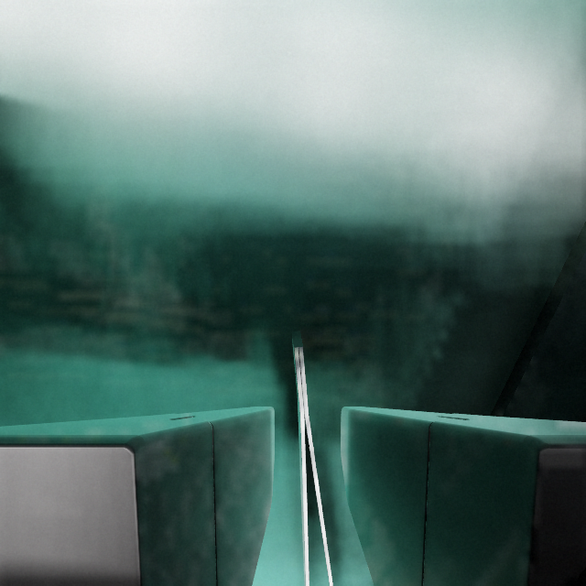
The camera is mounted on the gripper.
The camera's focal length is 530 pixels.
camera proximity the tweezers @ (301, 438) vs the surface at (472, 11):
the surface at (472, 11)
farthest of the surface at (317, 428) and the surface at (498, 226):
the surface at (317, 428)
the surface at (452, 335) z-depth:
0.137 m
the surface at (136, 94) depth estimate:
0.106 m
